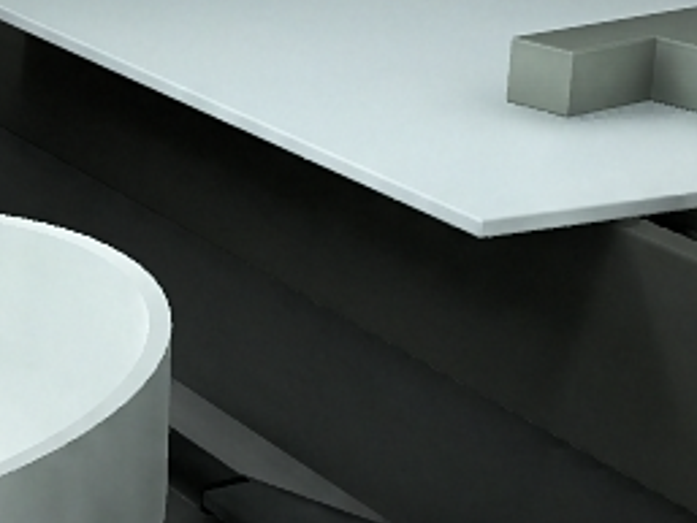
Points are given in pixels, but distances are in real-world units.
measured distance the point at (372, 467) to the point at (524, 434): 6 cm
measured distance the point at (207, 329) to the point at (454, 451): 9 cm
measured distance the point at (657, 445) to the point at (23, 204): 24 cm
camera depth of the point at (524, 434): 41 cm
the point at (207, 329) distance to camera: 50 cm
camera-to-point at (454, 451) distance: 43 cm
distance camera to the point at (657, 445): 37 cm
